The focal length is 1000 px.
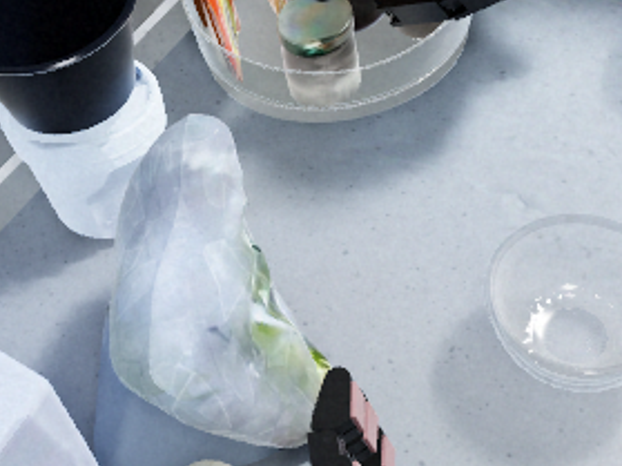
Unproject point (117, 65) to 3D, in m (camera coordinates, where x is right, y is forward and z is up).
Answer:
(-0.143, 0.724, 0.123)

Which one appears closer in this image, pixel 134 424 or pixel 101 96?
pixel 134 424

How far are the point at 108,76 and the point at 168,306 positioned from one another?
0.214 meters

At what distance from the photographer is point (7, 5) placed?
76.9 cm

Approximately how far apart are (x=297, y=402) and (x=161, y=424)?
0.311ft

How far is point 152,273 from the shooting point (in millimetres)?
591

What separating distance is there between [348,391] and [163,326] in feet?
0.461

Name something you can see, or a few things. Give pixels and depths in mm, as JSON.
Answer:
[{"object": "black tub", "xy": [47, 25], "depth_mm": 796}, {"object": "orange seasoning packet", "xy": [212, 3], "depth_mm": 819}]

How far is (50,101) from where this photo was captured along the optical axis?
2.336 ft

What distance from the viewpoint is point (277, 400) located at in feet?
2.163

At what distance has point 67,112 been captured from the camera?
2.389 feet

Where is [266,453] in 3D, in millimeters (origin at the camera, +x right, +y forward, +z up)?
(-32, 714, -155)

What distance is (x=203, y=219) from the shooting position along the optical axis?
1.968 ft

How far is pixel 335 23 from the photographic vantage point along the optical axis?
0.825 m

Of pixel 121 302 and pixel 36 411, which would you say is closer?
pixel 36 411

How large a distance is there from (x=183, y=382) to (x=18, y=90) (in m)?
0.250

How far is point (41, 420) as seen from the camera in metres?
0.478

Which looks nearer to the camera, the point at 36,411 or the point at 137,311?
the point at 36,411
